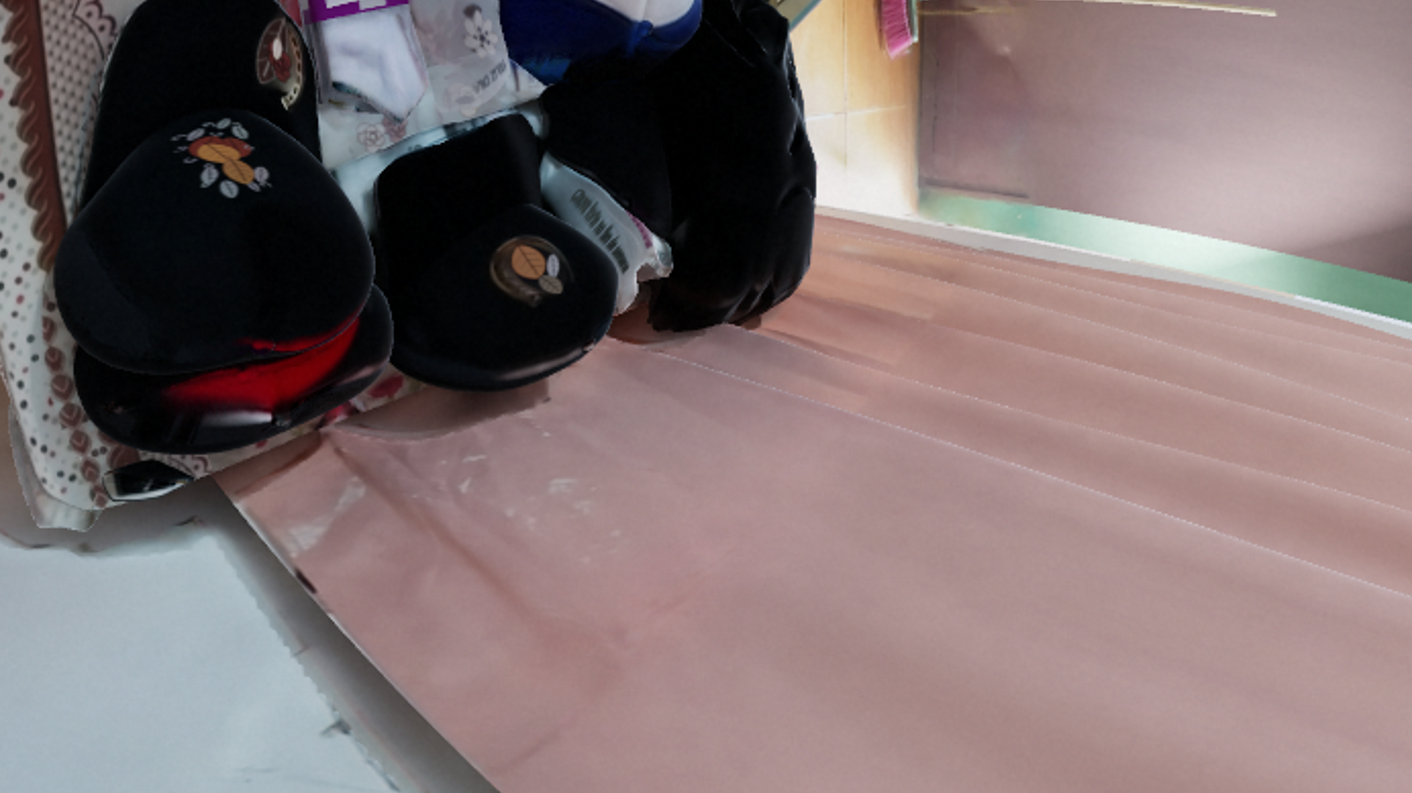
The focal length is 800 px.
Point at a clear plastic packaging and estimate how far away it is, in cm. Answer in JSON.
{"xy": [447, 23], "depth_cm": 58.5}
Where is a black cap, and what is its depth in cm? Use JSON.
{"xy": [500, 288], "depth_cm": 59.4}
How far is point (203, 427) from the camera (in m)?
0.457
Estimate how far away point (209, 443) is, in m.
0.467
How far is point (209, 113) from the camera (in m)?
0.458
